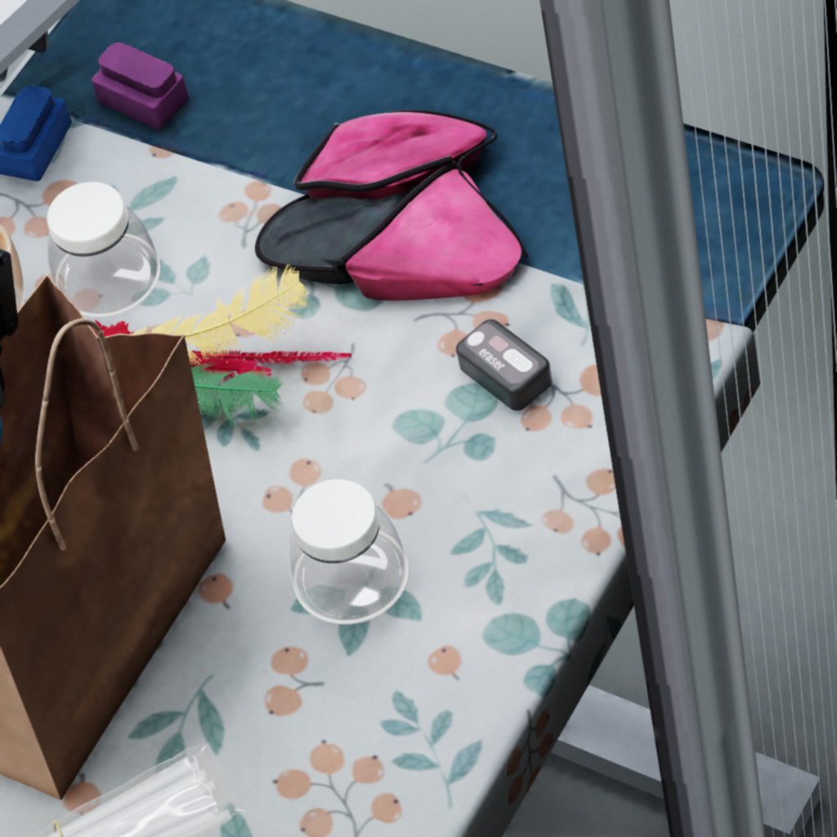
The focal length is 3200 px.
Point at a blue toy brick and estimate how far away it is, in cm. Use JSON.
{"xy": [37, 134], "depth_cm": 228.8}
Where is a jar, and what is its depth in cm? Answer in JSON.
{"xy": [109, 285], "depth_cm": 218.5}
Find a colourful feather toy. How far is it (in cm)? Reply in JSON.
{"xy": [249, 378], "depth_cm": 211.7}
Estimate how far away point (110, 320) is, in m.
2.209
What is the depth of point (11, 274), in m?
1.820
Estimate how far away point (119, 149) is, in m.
2.303
